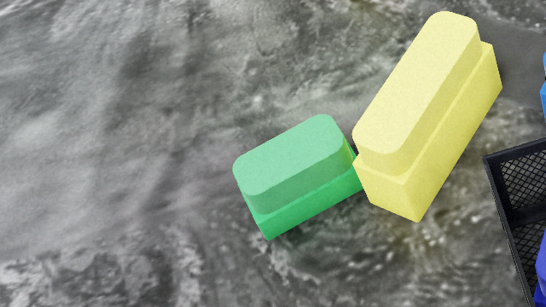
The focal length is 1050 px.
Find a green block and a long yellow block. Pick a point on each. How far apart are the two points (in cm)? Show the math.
Green block: pixel (264, 173), depth ≈ 54.5 cm
Long yellow block: pixel (441, 72), depth ≈ 52.9 cm
Difference in the image plane ≈ 10.5 cm
Depth difference = 54.5 - 52.9 = 1.6 cm
Distance = sqrt(difference in the image plane^2 + depth difference^2) = sqrt(10.5^2 + 1.6^2) = 10.6 cm
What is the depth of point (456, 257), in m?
0.527
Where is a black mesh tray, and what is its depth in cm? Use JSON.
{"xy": [496, 180], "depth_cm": 50.3}
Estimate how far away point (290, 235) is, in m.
0.562
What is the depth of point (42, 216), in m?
0.618
